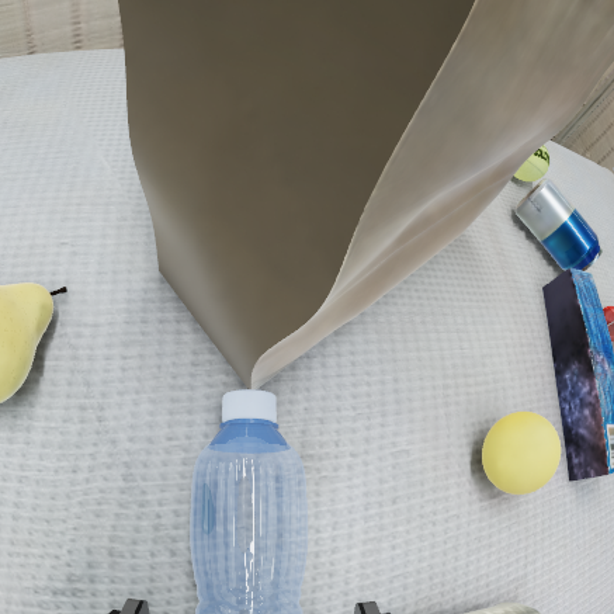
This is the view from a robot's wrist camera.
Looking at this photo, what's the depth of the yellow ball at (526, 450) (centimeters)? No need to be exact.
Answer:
Looks like 24 cm.
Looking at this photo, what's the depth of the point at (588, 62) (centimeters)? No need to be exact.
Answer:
Looks like 16 cm.
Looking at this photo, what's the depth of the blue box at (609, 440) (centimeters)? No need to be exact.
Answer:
Looks like 28 cm.
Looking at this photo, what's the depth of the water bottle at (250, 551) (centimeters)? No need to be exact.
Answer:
Looks like 16 cm.
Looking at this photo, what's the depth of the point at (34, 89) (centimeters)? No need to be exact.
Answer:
Looks like 32 cm.
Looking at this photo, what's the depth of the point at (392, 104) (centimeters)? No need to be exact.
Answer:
Looks like 8 cm.
